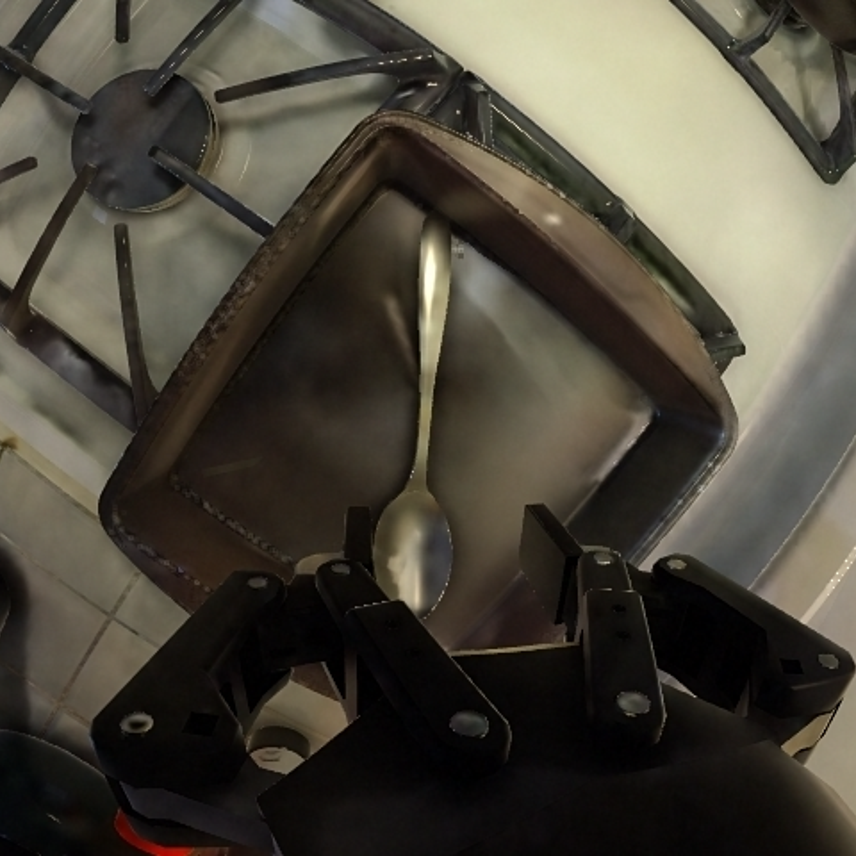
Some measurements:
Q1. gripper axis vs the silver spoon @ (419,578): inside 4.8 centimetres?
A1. No

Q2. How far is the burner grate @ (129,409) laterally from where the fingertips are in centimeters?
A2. left by 14.9

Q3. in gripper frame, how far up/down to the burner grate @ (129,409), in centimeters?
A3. up by 1.6

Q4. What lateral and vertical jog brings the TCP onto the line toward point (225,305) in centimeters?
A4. left by 7.6; up by 6.9

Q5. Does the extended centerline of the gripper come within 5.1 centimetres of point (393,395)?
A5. Yes

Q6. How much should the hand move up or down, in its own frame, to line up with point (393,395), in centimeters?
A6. up by 2.5

